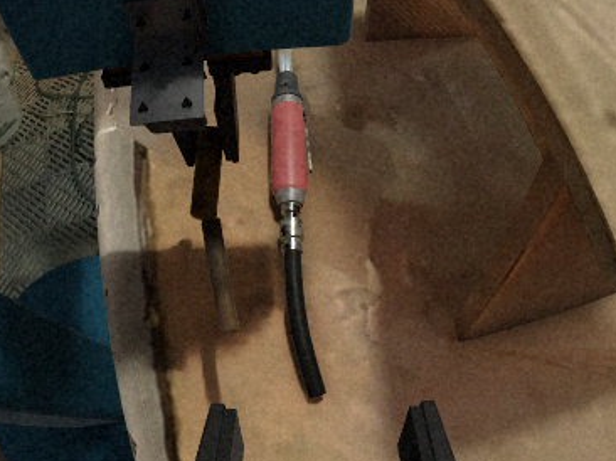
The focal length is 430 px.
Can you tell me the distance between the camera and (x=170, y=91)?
13.8cm

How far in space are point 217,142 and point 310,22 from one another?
3.88 inches

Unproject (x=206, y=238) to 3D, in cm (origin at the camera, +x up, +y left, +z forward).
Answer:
(-0.4, 4.9, 20.2)

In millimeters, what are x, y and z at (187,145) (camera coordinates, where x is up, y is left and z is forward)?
(44, 64, 216)

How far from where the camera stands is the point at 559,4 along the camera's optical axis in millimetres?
156

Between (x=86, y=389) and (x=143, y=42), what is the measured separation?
58.2cm

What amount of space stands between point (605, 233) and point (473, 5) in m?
0.116

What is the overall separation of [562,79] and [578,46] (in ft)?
0.094

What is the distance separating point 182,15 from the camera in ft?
0.437

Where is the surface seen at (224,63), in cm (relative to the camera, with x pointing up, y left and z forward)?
(6.8, 3.4, 16.3)

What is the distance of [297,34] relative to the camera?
0.488 feet

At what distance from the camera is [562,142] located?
0.413 ft

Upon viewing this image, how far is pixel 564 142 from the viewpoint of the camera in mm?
125

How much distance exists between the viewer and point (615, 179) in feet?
0.380

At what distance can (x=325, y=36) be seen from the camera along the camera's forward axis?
0.494ft

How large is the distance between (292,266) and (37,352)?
0.392 m

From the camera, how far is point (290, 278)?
0.280 m

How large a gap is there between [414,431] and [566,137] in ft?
0.341

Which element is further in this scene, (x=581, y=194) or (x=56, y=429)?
(x=56, y=429)
